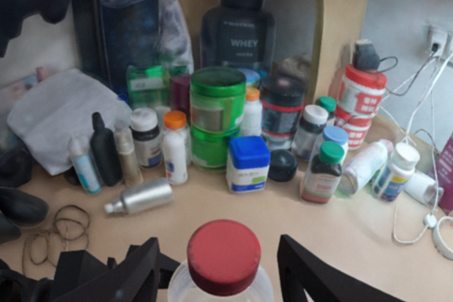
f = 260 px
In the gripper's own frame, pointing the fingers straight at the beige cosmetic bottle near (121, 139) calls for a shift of 15.2 cm left and 4.9 cm down.
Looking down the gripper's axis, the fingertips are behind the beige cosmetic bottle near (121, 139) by 27.6 cm.
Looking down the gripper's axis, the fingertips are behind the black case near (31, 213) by 17.5 cm.
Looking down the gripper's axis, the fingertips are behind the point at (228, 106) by 31.0 cm.
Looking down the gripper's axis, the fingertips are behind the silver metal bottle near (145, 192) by 25.9 cm.
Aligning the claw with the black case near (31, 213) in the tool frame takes 29.9 cm left and 13.3 cm down.
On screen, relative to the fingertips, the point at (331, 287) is lower.
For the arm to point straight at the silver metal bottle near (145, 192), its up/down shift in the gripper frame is 13.5 cm down.
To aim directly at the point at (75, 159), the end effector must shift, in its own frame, down.
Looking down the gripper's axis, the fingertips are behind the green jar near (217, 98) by 30.7 cm.
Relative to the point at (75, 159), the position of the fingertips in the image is lower.
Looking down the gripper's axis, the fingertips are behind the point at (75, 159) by 25.8 cm.
